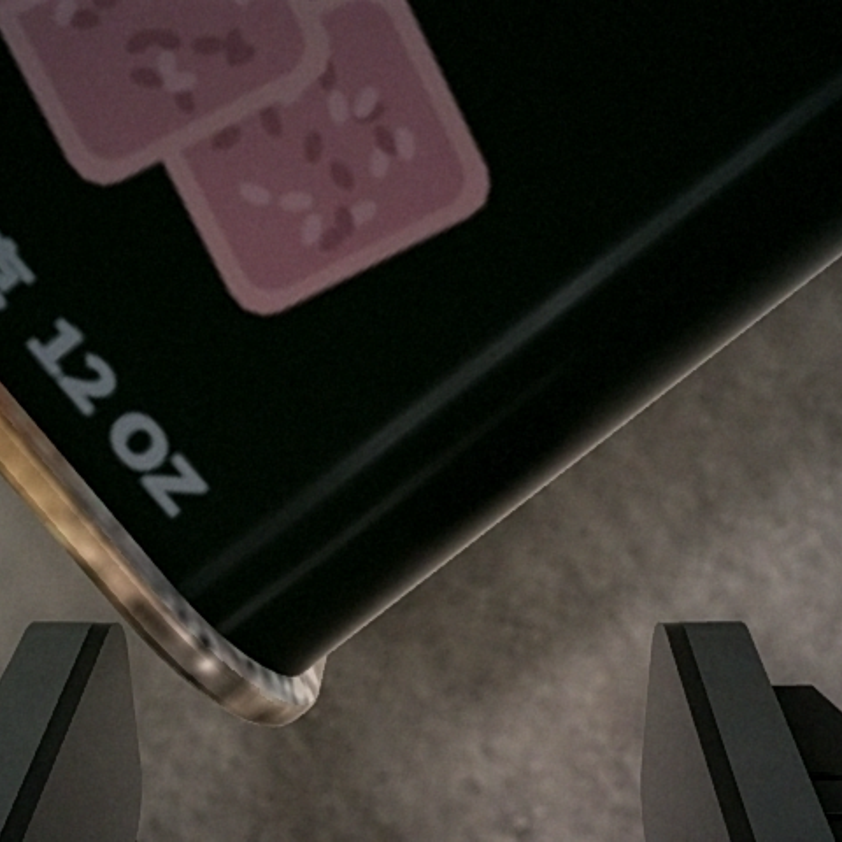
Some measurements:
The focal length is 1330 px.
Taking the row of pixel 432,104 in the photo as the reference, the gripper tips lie below it.
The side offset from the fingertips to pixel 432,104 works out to 0.3 centimeters right.
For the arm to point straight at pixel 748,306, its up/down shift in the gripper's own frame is 3.6 centimeters up.
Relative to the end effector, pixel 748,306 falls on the right.
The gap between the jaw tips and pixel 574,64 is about 5.6 centimeters.
